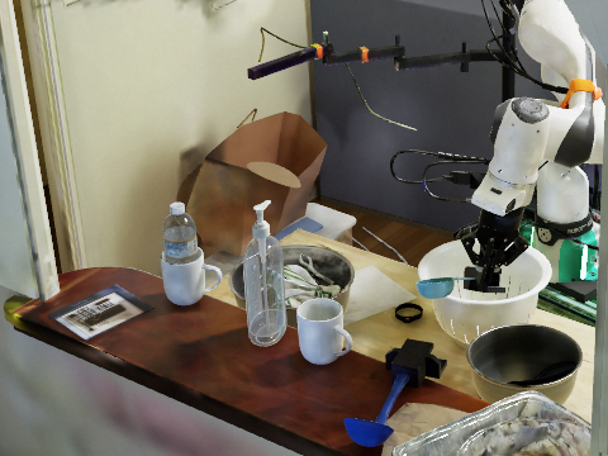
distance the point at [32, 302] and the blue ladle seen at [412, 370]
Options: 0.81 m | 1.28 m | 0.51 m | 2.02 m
0.81 m
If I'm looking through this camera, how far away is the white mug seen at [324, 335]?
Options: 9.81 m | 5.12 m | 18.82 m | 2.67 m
2.67 m
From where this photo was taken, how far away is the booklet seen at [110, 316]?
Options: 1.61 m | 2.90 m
2.90 m
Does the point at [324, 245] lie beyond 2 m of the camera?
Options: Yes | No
Yes
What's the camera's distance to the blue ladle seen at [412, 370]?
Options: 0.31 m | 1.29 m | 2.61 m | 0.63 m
2.61 m
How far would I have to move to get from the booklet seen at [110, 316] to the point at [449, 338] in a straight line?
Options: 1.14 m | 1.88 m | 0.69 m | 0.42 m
0.69 m
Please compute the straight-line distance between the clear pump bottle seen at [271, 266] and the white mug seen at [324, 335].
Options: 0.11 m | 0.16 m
0.16 m
